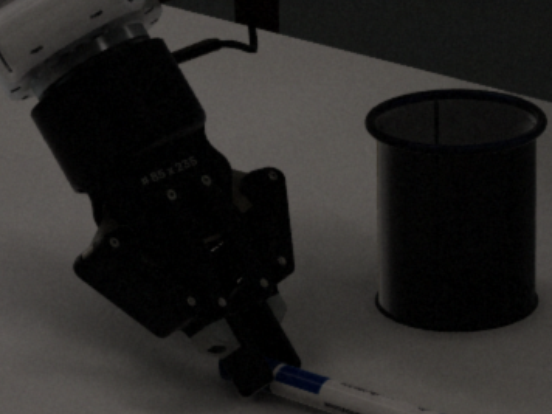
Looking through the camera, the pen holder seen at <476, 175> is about 1.86m away.
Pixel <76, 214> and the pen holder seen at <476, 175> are 0.29m apart.
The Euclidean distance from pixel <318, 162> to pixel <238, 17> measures 1.36m.
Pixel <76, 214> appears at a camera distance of 2.05m.
